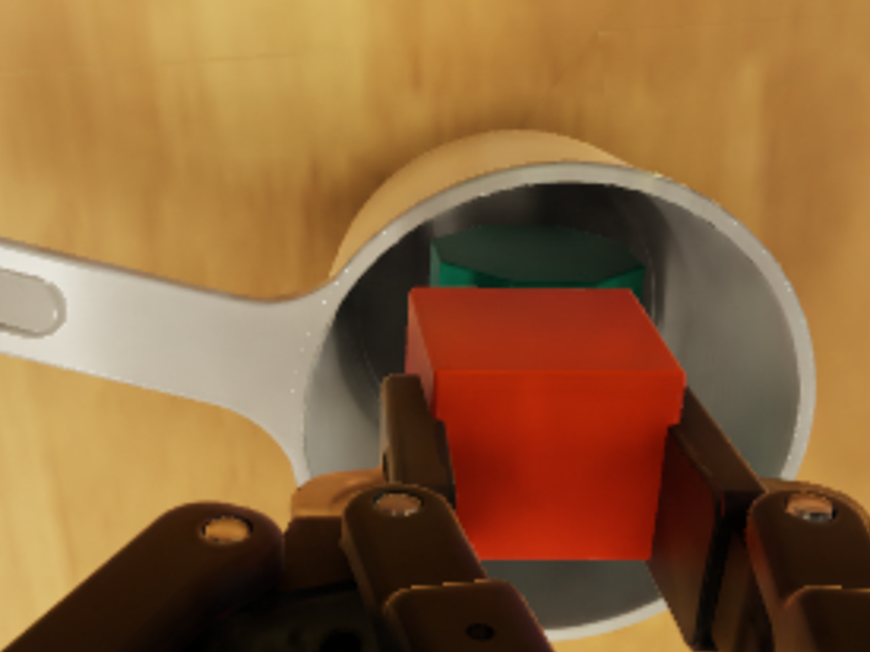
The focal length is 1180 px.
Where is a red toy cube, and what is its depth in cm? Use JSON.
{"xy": [558, 438], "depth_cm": 15.3}
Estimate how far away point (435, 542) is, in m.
0.118
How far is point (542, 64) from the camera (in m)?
0.227
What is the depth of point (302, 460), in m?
0.198
